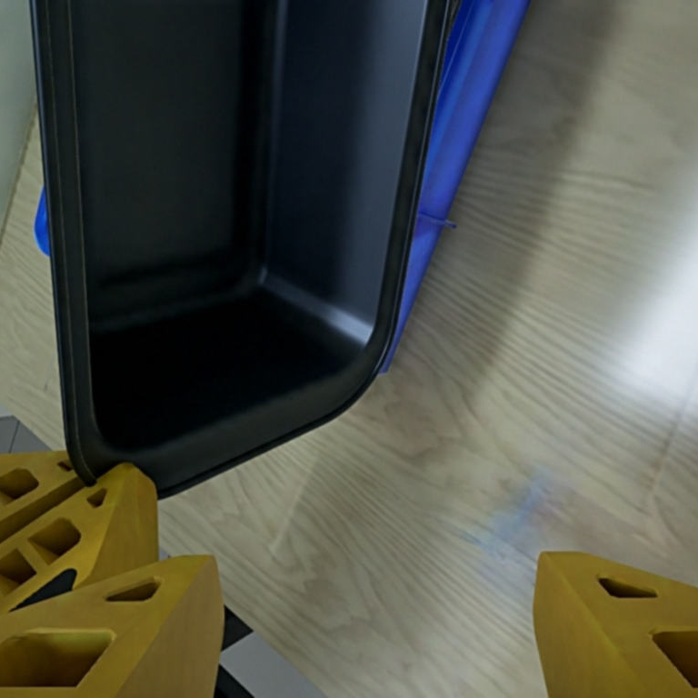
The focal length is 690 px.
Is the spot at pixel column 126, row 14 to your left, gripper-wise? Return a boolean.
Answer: true
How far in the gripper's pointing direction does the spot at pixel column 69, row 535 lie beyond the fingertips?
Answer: It's 7 centimeters.
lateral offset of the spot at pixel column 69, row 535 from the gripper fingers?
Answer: My estimate is 8 centimeters to the left.
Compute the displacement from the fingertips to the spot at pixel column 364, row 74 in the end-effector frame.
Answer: It's 0 centimeters to the left, 5 centimeters up and 17 centimeters forward.
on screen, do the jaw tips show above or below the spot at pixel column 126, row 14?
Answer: In the frame, the jaw tips are below the spot at pixel column 126, row 14.
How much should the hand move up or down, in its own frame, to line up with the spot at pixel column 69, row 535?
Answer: The gripper's vertical error to the spot at pixel column 69, row 535, expressed in its own frame, is 5 centimeters down.
